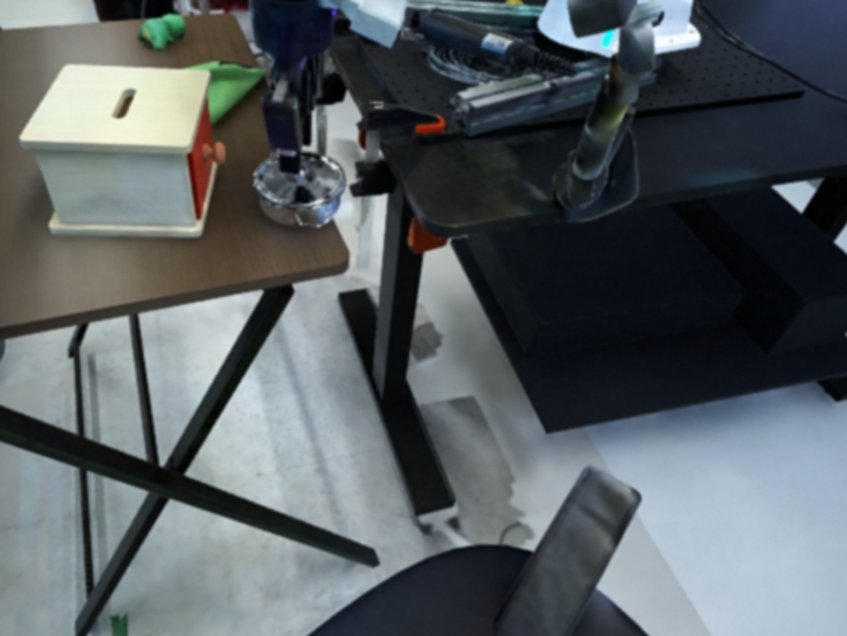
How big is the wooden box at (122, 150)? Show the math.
Actual size ≈ 17.9 cm
Edge pixels: (30, 149), (224, 153)
Size in pixels = √((224 − 30)² + (153 − 149)²) = 194 px
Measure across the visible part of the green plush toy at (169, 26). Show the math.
Actual size ≈ 6.4 cm
Edge pixels: (147, 40), (182, 18)
Size in pixels = √((182 − 147)² + (40 − 18)²) = 41 px
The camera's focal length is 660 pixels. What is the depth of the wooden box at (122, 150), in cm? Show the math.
Distance = focal length × actual size / size in pixels = 660 × 17.9 / 194 = 60.9 cm
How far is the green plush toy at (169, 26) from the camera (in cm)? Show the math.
Distance = focal length × actual size / size in pixels = 660 × 6.4 / 41 = 103.0 cm
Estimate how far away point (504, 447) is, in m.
1.357
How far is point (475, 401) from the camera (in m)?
1.436
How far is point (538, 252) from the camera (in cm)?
137.4
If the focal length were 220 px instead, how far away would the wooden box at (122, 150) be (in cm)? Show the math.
Distance = focal length × actual size / size in pixels = 220 × 17.9 / 194 = 20.3 cm
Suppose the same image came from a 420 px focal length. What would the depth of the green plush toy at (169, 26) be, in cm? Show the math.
Distance = focal length × actual size / size in pixels = 420 × 6.4 / 41 = 65.6 cm
